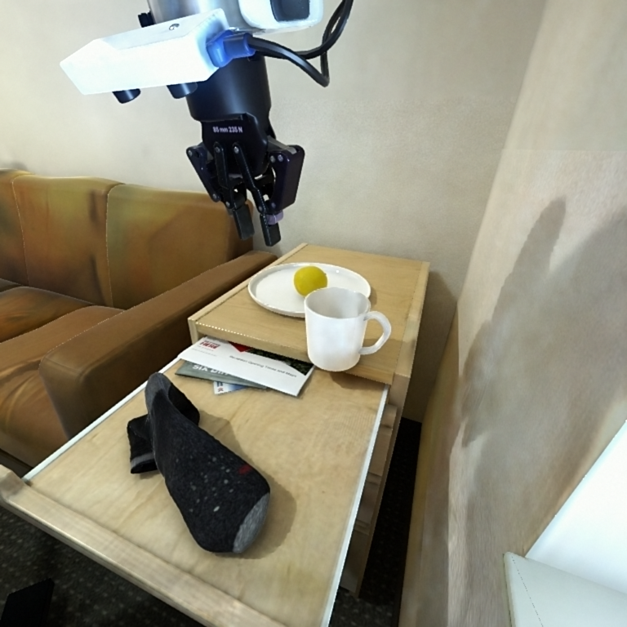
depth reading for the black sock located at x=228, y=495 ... 29.8cm
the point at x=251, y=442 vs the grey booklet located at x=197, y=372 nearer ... the point at x=251, y=442
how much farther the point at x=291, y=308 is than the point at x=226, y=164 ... 31.0cm
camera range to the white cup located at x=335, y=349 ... 43.9cm
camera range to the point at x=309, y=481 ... 35.4cm
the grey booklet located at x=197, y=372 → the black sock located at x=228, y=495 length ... 23.8cm
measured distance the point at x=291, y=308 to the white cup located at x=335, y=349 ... 20.9cm
